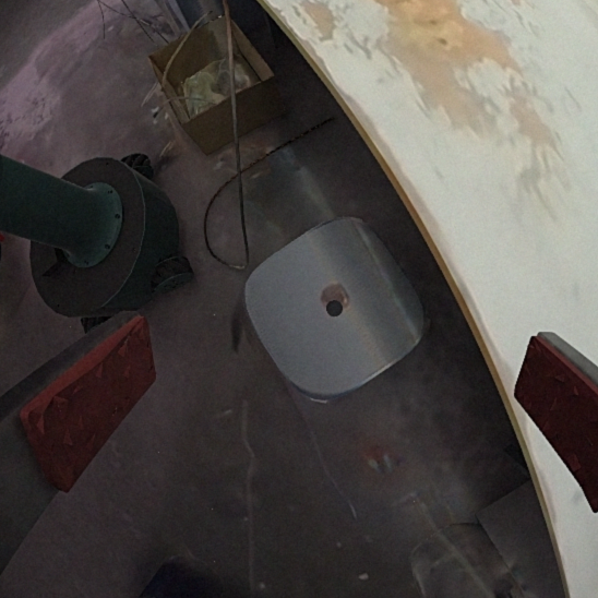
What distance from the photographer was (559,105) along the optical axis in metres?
0.237

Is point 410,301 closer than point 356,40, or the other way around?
point 356,40

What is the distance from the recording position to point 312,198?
106.2 centimetres

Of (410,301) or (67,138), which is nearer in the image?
(410,301)

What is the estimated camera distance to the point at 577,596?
0.676 ft

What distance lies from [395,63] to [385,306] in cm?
39.7

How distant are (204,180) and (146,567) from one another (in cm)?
162.1

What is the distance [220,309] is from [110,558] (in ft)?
4.358

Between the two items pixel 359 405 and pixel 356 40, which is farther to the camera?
pixel 359 405

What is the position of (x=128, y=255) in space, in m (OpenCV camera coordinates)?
(-0.456, -0.115, 0.842)

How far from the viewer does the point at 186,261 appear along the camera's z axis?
3.290ft

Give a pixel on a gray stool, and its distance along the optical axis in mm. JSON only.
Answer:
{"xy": [305, 294], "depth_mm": 594}

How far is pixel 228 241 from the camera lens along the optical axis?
109.0 cm

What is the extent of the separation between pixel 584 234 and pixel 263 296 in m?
0.491

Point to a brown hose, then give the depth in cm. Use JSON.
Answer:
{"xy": [228, 13], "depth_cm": 42.2}

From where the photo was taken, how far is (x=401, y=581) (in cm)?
97.0

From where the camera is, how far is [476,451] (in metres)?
0.965

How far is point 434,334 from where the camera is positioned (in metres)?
1.000

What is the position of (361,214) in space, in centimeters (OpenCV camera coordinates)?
(19.3, -26.4, 104.1)
